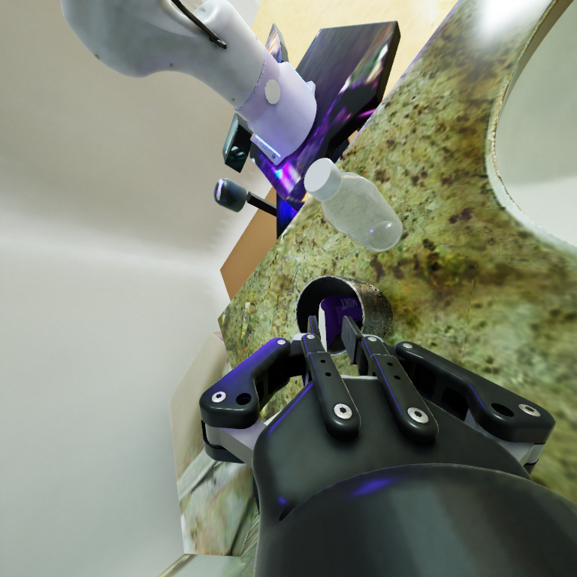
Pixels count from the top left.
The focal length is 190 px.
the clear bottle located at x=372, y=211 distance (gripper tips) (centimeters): 11.1
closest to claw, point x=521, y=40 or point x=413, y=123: point x=413, y=123
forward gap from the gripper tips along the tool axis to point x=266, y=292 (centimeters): 25.0
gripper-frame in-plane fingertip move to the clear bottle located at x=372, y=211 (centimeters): 4.0 to the right and 9.7 up
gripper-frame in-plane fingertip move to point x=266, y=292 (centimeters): 9.3 to the left and 4.5 down
